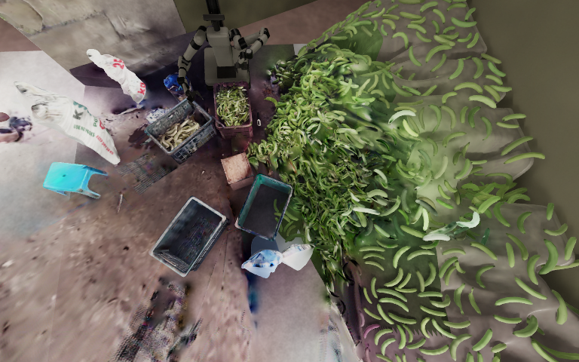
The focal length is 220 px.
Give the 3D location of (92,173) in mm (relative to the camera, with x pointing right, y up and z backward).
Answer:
(-1820, 73, -2055)

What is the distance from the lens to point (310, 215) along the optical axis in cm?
218.8

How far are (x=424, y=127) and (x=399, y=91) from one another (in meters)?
0.377

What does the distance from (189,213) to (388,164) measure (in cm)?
182.3

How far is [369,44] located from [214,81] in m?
1.634

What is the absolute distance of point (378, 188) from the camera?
6.177 ft

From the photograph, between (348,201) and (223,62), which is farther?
(223,62)

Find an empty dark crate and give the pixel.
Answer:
(196, 213)

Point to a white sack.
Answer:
(120, 70)

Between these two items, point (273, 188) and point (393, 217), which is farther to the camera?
point (273, 188)

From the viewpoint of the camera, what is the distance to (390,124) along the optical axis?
1893 mm

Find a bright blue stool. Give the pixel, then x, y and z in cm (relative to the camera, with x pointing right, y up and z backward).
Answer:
(65, 177), at (-197.3, 3.0, -196.5)

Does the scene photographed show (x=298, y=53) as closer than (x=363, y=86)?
No

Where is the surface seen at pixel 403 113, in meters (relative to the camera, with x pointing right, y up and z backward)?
(0.943, 0.557, -1.838)

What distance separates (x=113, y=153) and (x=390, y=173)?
2.629 meters

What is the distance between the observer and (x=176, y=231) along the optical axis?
6.621 ft

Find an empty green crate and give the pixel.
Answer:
(265,191)

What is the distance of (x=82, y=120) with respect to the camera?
6.104 ft

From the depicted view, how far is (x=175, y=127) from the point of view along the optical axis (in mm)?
2251

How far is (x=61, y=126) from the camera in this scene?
1713 mm

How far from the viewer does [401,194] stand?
1820 millimetres
